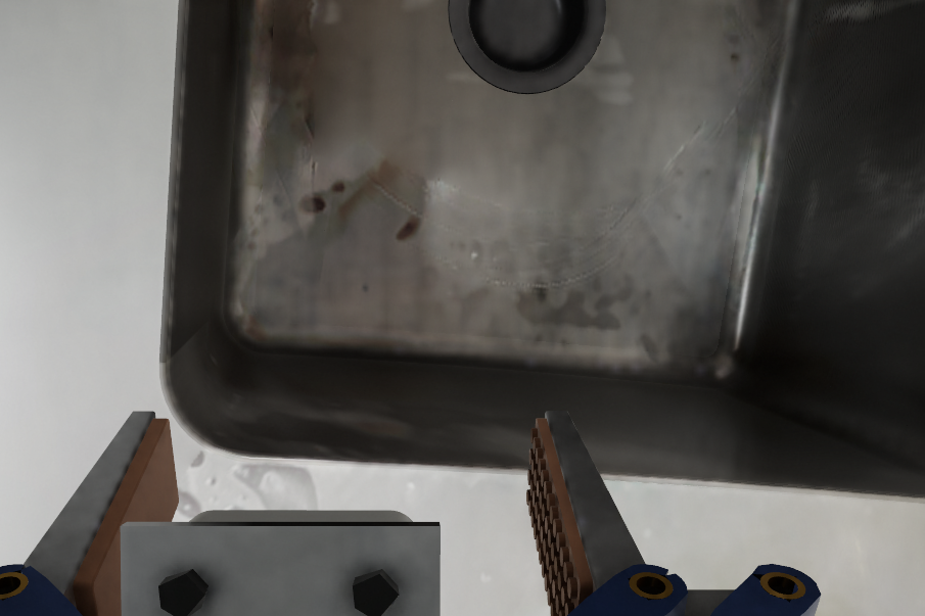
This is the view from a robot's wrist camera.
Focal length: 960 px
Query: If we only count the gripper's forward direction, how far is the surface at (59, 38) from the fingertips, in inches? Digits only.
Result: 7.5
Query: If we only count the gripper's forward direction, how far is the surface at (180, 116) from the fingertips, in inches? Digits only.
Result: 7.5
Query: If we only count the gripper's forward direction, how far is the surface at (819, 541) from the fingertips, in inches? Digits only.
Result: 6.7
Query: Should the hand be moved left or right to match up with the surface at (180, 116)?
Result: left
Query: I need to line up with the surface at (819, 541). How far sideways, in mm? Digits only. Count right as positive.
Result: 193
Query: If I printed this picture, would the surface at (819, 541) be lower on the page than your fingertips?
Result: yes
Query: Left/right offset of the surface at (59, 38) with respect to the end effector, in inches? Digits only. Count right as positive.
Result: -4.5
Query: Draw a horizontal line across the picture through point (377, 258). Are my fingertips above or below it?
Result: below
